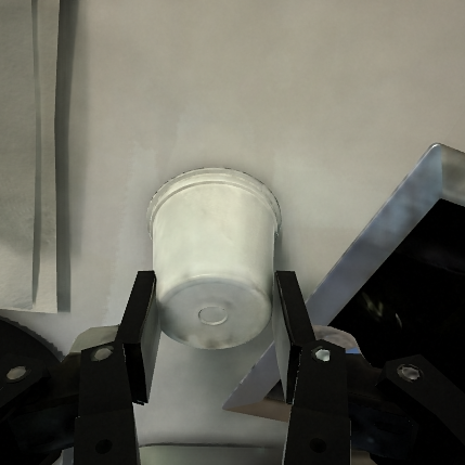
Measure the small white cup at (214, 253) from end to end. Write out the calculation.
True size ≈ 6.1 cm
Edge pixels: (214, 168), (214, 348)
Size in the image = 348 - 168 = 180 px
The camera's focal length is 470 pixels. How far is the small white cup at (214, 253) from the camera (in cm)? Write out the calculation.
Distance from the camera = focal length · true size / size in the image = 470 · 6.1 / 180 = 15.9 cm
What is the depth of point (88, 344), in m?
0.124
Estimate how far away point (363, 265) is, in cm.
19.3
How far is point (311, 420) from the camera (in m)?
0.089
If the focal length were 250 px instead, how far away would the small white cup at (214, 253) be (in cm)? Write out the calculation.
Distance from the camera = focal length · true size / size in the image = 250 · 6.1 / 180 = 8.5 cm
